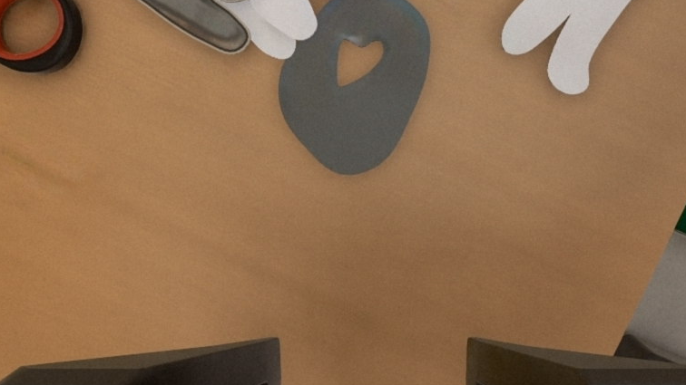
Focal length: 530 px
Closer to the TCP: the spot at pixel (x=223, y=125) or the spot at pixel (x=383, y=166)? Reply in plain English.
Pretty sure it's the spot at pixel (x=383, y=166).
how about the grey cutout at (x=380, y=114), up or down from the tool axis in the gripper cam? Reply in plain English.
Needs to go up.
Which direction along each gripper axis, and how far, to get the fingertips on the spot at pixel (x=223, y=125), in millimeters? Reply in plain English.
It's 59 mm to the left, 60 mm up and 74 mm forward.
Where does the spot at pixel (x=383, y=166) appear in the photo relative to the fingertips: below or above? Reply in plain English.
The spot at pixel (x=383, y=166) appears above the fingertips in the photo.
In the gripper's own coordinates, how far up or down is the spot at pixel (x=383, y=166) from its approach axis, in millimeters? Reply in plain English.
For the arm to point straight at the spot at pixel (x=383, y=166), its up/down shift in gripper coordinates is 45 mm up.
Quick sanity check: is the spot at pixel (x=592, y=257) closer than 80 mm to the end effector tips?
No
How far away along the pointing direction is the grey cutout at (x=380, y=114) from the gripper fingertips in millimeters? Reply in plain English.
70 mm more.
